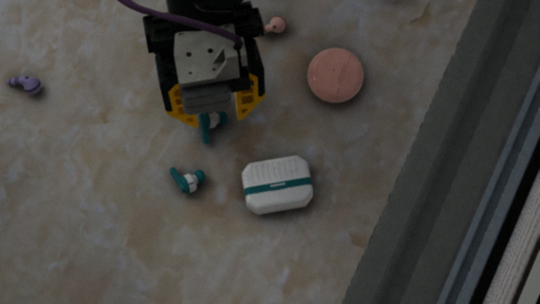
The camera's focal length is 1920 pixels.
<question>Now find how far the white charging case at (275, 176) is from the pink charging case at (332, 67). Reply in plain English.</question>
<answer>The estimated distance from the white charging case at (275, 176) to the pink charging case at (332, 67) is 0.4 feet.</answer>
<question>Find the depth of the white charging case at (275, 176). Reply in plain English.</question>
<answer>Judging by eye, the white charging case at (275, 176) is 5.6 feet from the camera.</answer>
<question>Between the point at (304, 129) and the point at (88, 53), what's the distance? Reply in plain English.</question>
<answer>The straight-line distance between the point at (304, 129) and the point at (88, 53) is 0.7 feet.</answer>
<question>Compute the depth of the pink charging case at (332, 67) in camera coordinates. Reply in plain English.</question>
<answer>In this image, the depth of the pink charging case at (332, 67) is roughly 5.8 feet.</answer>
